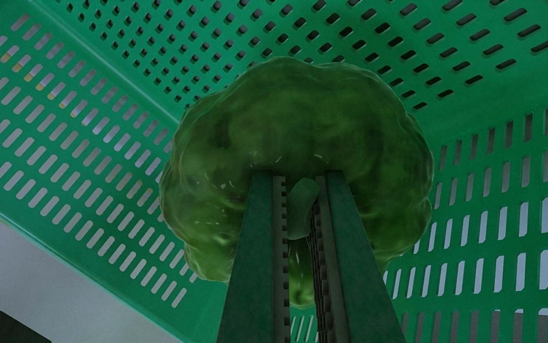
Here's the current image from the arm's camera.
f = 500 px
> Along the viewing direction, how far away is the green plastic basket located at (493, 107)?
around 187 mm
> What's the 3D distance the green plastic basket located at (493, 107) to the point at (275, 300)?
around 136 mm
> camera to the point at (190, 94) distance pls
around 279 mm
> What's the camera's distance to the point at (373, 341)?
around 81 mm
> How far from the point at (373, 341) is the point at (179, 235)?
around 77 mm
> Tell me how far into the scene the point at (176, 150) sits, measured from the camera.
around 138 mm
